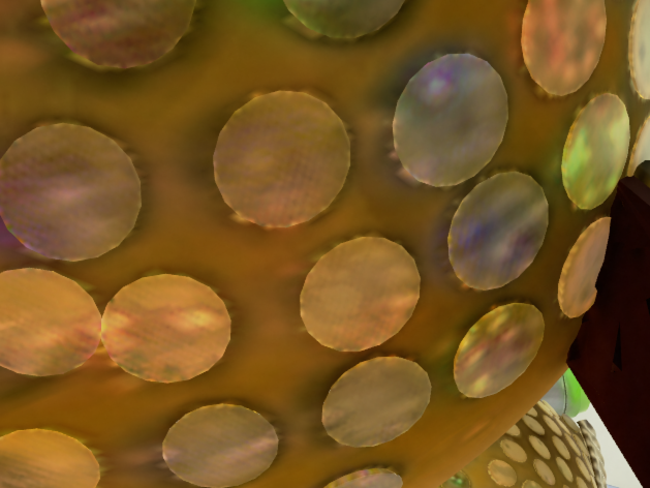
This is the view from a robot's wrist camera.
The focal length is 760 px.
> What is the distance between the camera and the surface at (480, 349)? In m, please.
0.067 m.
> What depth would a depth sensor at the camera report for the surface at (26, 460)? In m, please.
0.062 m.
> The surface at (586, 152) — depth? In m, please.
0.066 m.
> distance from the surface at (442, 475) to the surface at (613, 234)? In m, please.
0.033 m.
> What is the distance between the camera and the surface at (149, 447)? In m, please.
0.064 m.
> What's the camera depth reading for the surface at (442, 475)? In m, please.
0.086 m.
